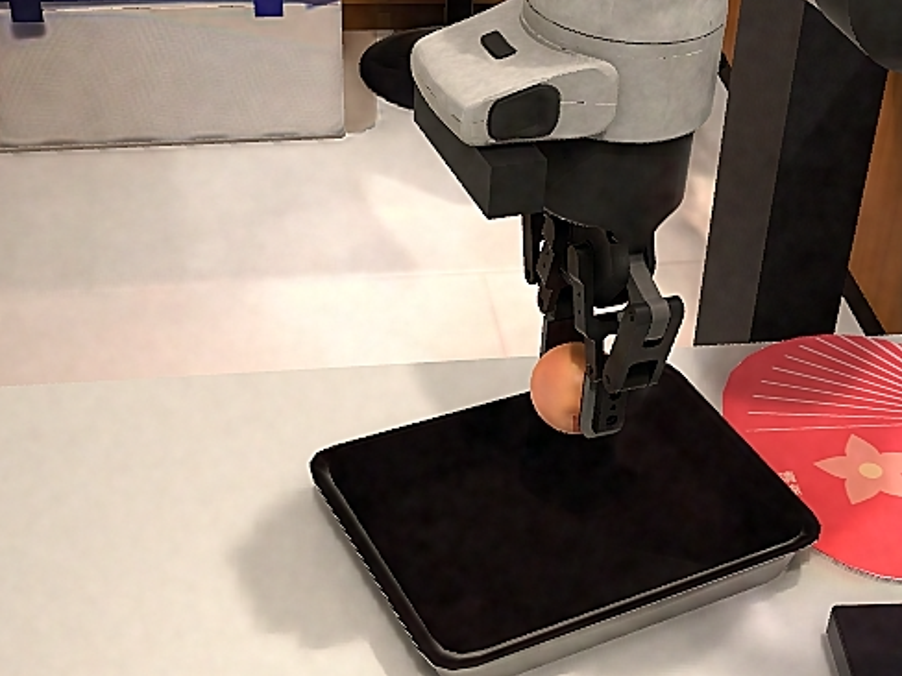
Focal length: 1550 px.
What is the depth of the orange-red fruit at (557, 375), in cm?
78.4
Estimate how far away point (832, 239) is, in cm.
205.4
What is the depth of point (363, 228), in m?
2.59
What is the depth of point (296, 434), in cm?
92.0
